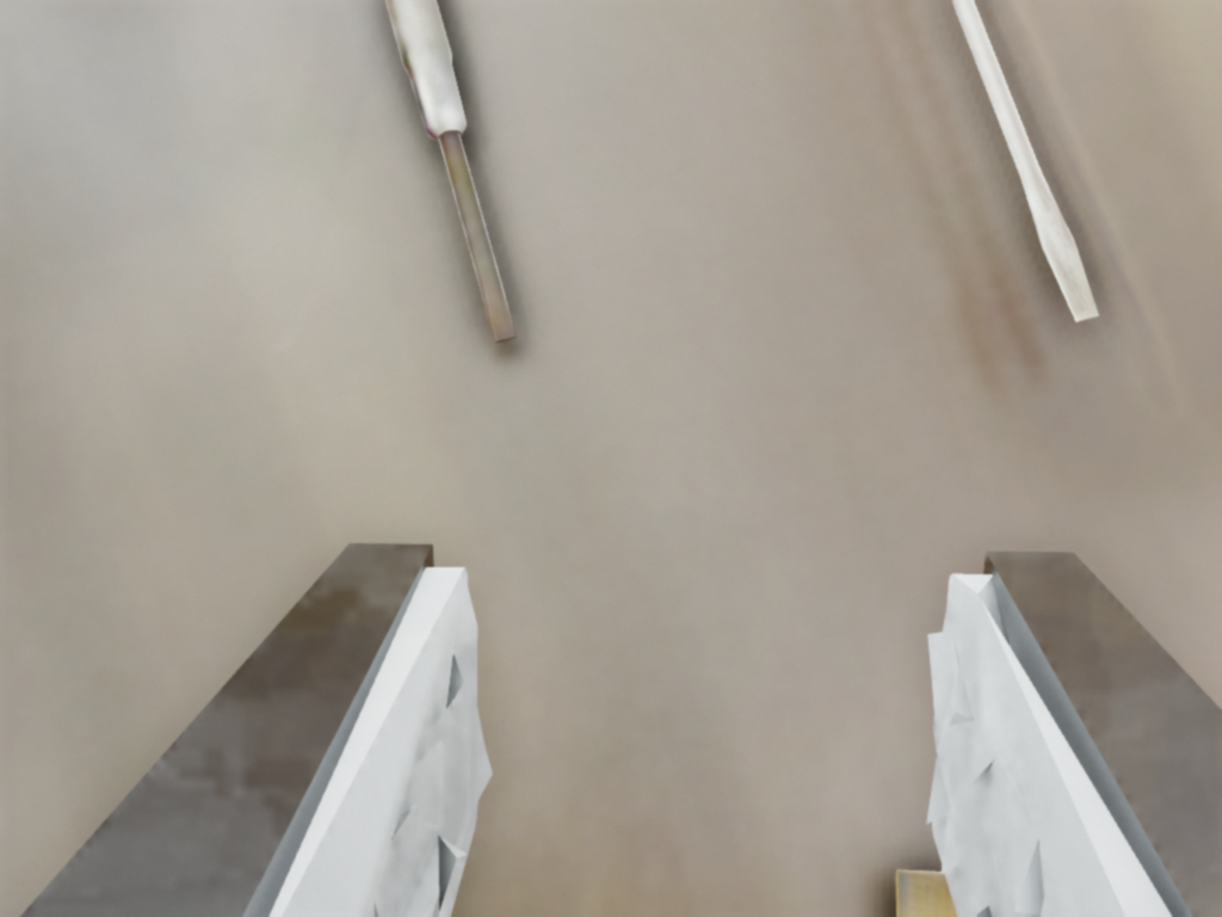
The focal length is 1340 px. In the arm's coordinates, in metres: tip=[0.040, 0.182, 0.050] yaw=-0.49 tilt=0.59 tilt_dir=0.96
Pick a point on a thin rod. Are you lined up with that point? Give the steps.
Thin rod: at (426, 47)
Spot straight below the gripper: (645, 760)
Offset right in the image ≈ -0.024 m
Offset up in the image ≈ 0.070 m
Image right, in the arm's axes = (cos(yaw), sin(yaw)) = (cos(-0.49), sin(-0.49)) = (0.882, -0.471)
Image up, in the arm's axes = (-sin(yaw), cos(yaw)) = (0.471, 0.882)
Move = offset right * image right + offset up * image up = -0.024 * (0.882, -0.471) + 0.070 * (0.471, 0.882) = (0.012, 0.073) m
Target = tip + move = (0.040, 0.182) + (0.012, 0.073) = (0.052, 0.255) m
Distance to move = sqrt(0.012^2 + 0.073^2) = 0.074 m
Lined up (within 0.02 m)? 0.074 >= 0.02, so no
